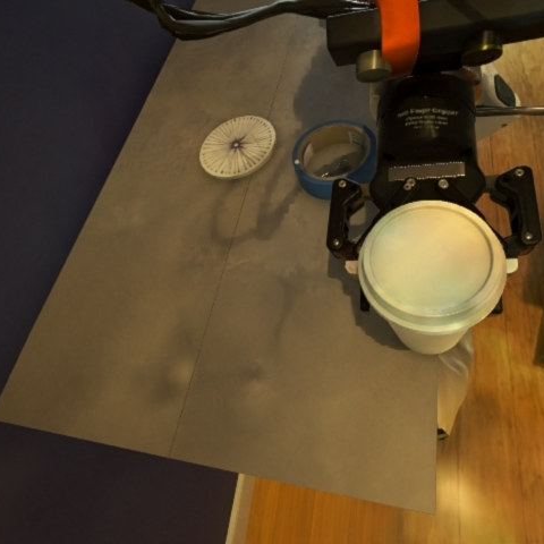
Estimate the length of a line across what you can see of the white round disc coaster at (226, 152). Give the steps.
Physical size: about 10.3 cm
Edges: (201, 166), (274, 130)
Size in the image = sqrt((274 - 201)^2 + (166 - 130)^2) = 81 px
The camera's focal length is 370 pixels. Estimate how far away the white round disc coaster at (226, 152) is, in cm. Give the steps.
Depth = focal length * physical size / size in the image = 370 * 10.3 / 81 = 47.0 cm
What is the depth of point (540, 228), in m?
0.243
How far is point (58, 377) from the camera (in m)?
0.387
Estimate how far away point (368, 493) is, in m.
0.275
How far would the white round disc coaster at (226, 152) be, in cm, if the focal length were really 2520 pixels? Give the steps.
Depth = focal length * physical size / size in the image = 2520 * 10.3 / 81 = 320.4 cm
